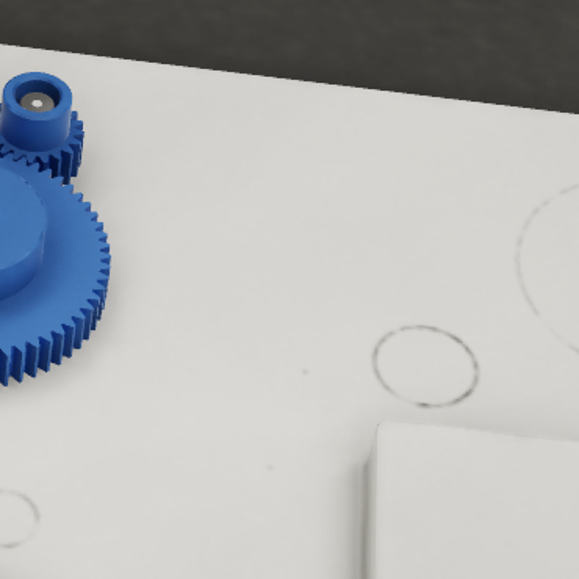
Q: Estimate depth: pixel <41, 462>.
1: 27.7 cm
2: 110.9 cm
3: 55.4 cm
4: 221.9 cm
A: 3
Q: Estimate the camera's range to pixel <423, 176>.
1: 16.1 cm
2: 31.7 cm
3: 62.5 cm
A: 3
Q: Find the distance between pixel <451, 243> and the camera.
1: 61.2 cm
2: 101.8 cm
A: 1
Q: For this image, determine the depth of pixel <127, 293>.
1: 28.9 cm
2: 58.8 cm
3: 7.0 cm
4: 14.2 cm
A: 2
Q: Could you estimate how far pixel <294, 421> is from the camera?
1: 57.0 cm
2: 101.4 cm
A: 1
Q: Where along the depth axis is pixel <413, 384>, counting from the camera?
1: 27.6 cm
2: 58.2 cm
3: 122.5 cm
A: 2
